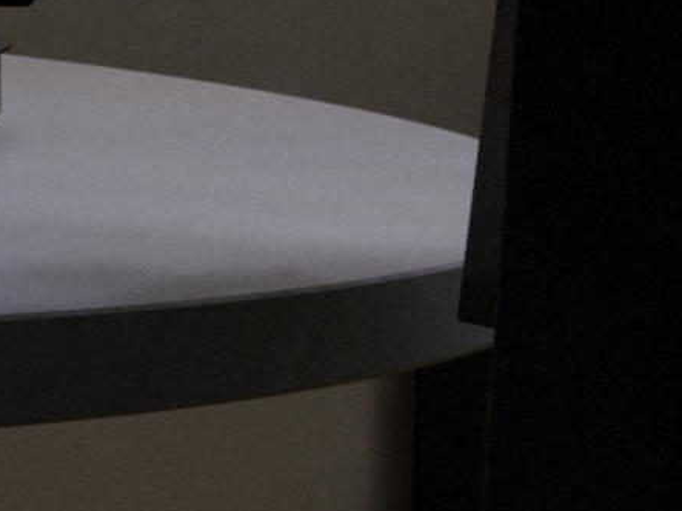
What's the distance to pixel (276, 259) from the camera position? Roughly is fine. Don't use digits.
one hundred seven centimetres
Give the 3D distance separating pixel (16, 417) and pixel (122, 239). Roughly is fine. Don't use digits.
fifteen centimetres
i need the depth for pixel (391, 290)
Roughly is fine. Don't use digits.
one hundred six centimetres
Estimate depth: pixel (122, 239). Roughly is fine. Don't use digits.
one hundred nine centimetres
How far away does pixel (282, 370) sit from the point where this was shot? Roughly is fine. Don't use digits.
one hundred two centimetres
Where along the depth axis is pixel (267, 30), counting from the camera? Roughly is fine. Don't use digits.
two hundred forty-nine centimetres
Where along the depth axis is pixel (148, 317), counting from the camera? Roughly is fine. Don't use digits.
ninety-eight centimetres
